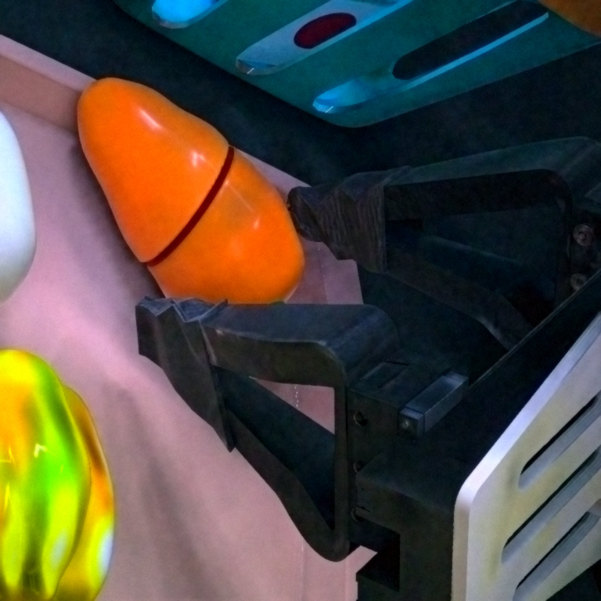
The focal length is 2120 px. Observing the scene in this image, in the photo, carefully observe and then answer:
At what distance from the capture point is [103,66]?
1.815 feet

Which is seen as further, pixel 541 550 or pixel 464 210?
pixel 464 210

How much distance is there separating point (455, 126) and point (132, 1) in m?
0.14

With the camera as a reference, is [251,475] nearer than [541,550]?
No

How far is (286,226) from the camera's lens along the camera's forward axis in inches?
20.18

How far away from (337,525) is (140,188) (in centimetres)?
10.5

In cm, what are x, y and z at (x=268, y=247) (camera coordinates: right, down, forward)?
(-0.8, -1.3, 50.6)

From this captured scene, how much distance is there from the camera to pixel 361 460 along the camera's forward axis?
43.2 centimetres

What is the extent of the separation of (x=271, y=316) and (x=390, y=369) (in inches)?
1.33

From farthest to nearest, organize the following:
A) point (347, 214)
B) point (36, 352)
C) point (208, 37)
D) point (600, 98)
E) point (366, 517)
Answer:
point (600, 98) > point (208, 37) > point (347, 214) > point (36, 352) > point (366, 517)

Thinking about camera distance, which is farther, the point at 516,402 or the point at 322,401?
the point at 322,401

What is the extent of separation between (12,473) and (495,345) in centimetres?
24.2

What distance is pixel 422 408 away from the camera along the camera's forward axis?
1.379 feet

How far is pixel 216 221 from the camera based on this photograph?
0.50 meters

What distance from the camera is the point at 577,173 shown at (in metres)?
0.49

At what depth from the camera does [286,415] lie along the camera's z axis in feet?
1.53

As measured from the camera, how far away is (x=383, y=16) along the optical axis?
1.787 ft

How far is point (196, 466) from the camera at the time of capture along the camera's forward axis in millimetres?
508

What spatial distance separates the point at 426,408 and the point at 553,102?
29.7cm

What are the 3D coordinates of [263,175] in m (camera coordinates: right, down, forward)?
(-0.009, -0.030, 0.516)

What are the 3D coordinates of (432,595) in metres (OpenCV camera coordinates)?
(0.025, 0.057, 0.409)

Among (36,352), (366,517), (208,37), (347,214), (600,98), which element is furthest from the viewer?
(600,98)

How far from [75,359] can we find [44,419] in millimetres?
86
